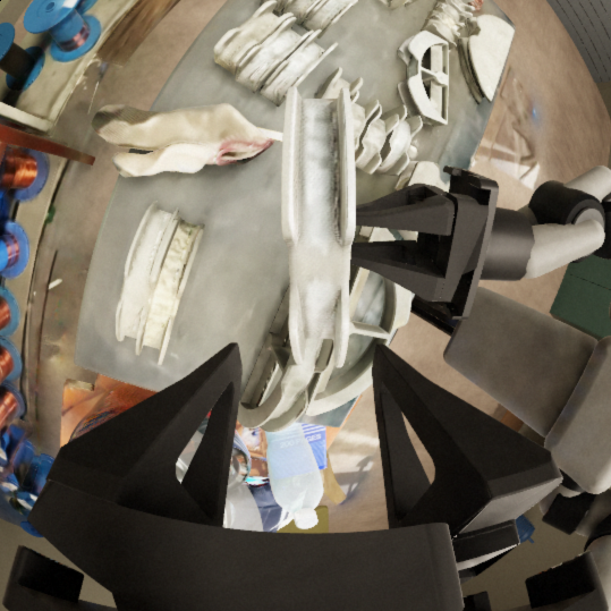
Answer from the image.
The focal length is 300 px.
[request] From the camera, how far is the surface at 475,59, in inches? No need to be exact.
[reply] 13 in.
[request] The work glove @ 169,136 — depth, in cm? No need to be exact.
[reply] Estimated at 26 cm.
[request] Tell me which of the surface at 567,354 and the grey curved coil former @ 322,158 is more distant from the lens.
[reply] The surface at 567,354 lies farther out.
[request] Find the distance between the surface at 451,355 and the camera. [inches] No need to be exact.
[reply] 21 in, roughly.
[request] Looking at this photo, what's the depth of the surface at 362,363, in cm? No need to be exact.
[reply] It's 46 cm away.
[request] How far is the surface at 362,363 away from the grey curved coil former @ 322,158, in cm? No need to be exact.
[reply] Best guess: 37 cm.
